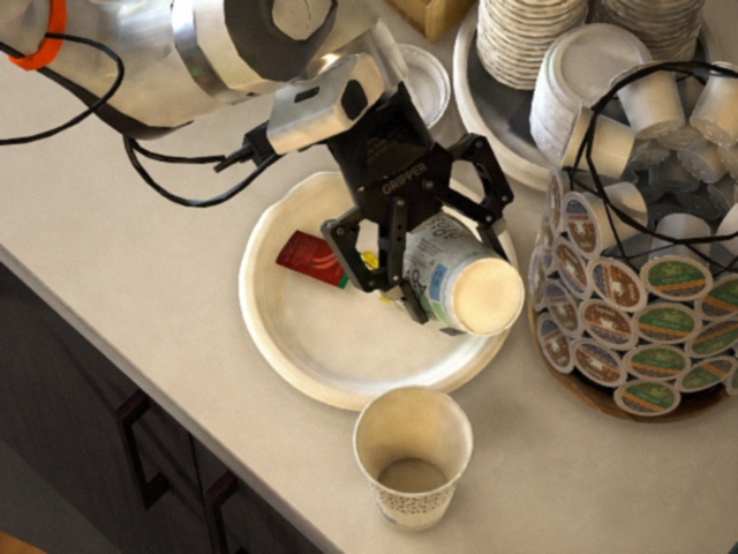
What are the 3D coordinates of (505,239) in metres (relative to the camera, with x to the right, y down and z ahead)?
(0.111, -0.030, 1.739)

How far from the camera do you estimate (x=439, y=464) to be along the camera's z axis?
1658mm

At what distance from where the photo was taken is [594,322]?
1.57 m

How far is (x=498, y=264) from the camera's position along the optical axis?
1563mm

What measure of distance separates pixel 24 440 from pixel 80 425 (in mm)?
306

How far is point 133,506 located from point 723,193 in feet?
2.73

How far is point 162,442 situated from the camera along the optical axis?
1887 mm

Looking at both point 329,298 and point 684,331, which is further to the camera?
point 329,298

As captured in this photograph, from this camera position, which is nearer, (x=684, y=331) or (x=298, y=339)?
(x=684, y=331)

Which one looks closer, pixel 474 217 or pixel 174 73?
pixel 174 73

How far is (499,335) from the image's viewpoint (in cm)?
169.9

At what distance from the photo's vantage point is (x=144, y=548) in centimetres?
230.9

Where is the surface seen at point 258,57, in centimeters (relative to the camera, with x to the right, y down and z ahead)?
(-7.3, -14.6, 142.6)

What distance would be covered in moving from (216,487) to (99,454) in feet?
1.27

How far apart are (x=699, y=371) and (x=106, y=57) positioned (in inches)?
19.68

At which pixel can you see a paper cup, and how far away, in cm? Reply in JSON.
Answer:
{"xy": [420, 446], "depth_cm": 165.2}

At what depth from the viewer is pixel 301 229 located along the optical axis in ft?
5.77

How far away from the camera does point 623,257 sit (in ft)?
4.87
